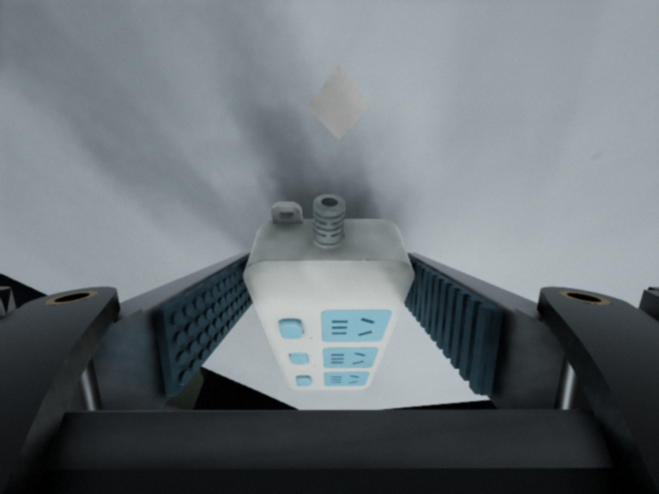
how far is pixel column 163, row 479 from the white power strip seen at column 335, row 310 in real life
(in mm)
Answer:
Around 89 millimeters
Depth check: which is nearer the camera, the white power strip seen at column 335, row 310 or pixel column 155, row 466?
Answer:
Pixel column 155, row 466
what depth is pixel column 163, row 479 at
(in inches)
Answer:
Around 0.6 inches
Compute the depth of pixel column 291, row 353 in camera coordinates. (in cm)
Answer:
Around 13.8 centimeters
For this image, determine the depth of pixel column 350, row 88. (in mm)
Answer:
Around 65 millimeters
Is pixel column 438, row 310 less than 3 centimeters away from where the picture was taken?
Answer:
Nope
